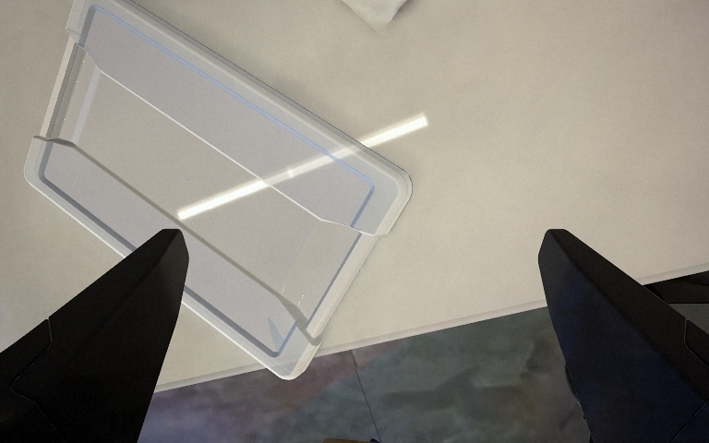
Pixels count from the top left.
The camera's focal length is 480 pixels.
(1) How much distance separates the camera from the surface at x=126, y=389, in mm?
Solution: 93 mm.
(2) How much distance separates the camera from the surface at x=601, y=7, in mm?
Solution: 241 mm.
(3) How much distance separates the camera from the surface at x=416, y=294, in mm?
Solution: 299 mm.
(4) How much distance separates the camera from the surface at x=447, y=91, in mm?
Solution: 273 mm.
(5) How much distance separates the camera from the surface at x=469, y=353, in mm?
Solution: 1191 mm.
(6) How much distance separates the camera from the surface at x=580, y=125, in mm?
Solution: 253 mm.
